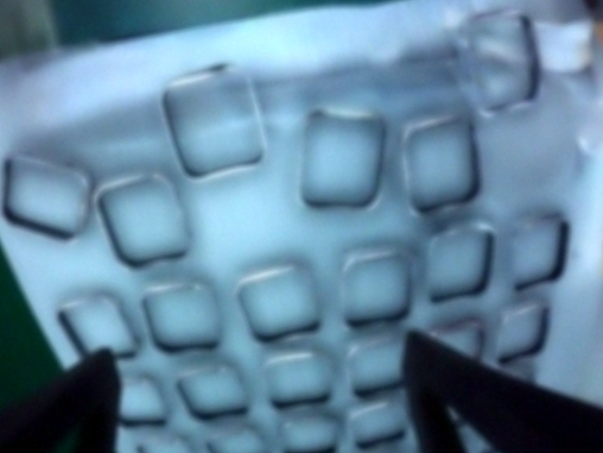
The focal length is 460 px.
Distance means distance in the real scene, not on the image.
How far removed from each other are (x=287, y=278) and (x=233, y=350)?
5.4 centimetres

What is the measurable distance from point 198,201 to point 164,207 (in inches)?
0.63

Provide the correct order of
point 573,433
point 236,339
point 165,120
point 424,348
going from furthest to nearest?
point 236,339
point 165,120
point 424,348
point 573,433

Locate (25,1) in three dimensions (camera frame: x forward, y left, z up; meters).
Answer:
(0.176, 0.135, 0.112)

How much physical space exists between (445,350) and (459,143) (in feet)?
0.423

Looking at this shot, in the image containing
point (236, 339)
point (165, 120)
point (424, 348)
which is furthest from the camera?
point (236, 339)

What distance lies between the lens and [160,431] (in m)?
0.266

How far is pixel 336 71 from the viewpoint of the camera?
0.607 ft

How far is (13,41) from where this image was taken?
18.4cm

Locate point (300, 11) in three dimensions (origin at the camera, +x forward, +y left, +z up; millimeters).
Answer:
(181, -1, 92)

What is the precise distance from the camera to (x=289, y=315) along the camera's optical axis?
0.759 feet

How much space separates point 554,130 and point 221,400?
23.7 cm

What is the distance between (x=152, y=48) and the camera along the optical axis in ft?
0.580

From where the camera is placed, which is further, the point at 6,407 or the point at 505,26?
the point at 505,26

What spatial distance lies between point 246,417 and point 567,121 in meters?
0.248

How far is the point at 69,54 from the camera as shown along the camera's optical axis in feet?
0.573

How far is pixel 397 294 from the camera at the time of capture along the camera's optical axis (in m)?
0.233

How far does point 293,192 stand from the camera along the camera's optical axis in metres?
0.201

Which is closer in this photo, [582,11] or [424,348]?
[424,348]

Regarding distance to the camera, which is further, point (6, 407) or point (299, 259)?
point (299, 259)

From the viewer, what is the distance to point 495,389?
2.85 inches

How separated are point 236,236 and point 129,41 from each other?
0.101 metres

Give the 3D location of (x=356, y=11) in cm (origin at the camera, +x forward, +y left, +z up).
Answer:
(18.2, -2.5, 9.3)
